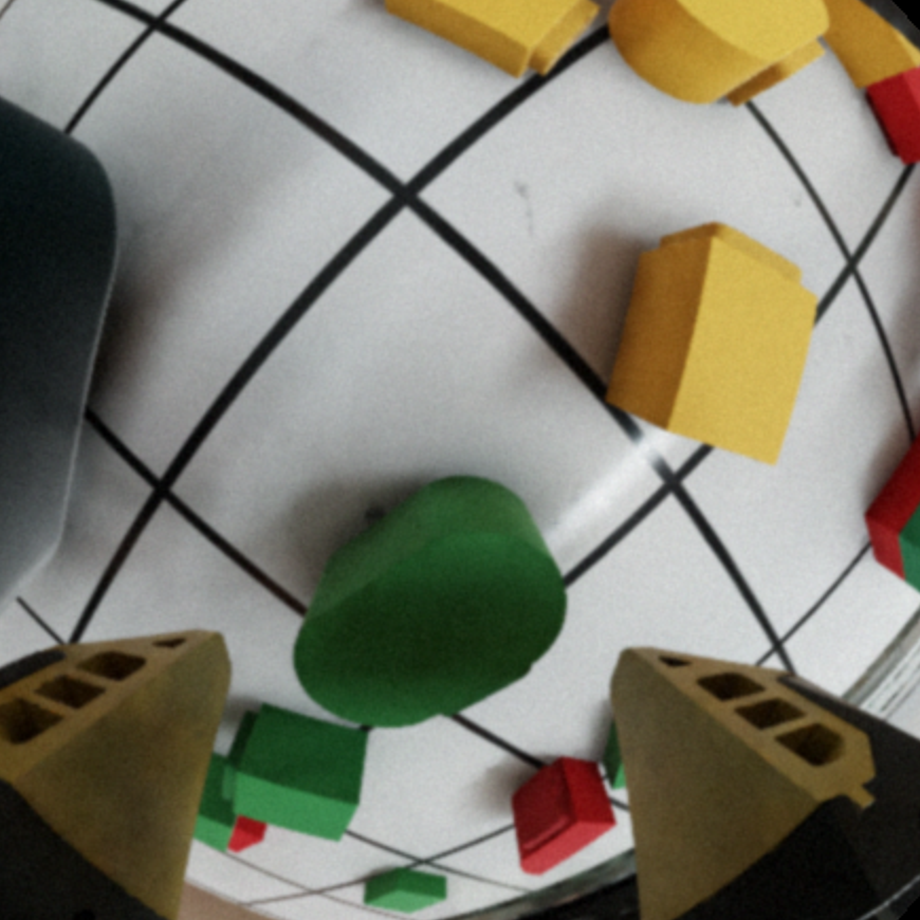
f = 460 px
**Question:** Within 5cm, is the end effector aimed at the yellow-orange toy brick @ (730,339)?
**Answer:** No

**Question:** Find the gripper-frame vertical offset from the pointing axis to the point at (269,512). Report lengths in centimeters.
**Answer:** 1.9 up

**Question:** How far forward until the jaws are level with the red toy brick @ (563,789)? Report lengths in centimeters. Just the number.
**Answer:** 1.4

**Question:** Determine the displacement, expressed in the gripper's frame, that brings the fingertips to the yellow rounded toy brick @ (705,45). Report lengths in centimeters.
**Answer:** 6.0 right / 13.7 up / 1.5 forward

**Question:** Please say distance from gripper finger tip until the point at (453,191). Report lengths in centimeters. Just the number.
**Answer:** 10.6

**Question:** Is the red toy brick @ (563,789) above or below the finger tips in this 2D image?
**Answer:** Below

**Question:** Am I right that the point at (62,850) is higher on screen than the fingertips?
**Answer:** No

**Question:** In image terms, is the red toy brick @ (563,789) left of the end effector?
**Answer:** No

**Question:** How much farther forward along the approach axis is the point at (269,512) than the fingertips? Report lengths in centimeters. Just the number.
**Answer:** 3.4

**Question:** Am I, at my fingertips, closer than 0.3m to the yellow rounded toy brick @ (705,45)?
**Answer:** Yes

